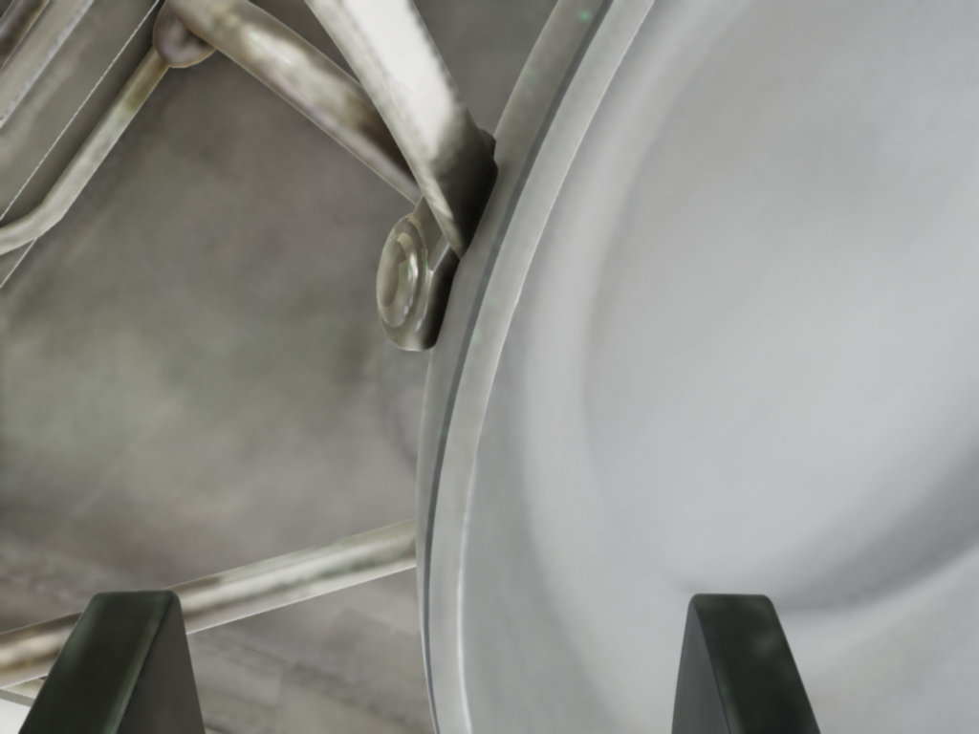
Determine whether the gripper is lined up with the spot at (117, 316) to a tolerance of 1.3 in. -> No
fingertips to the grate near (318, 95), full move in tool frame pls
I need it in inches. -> The fingertips will meet the grate near (318, 95) after a gripper-frame move of 0.6 in left, 1.7 in up and 1.7 in forward.
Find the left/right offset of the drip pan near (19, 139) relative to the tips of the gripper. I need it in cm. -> The left/right gap between the gripper fingers and the drip pan near (19, 139) measures 5.8 cm left.
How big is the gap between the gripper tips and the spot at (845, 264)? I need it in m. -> The spot at (845, 264) lies roughly 0.094 m from the fingertips.
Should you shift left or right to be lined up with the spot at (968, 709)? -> Compared with the jaws, the spot at (968, 709) is off to the right.
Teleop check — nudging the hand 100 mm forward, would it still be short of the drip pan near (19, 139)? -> No
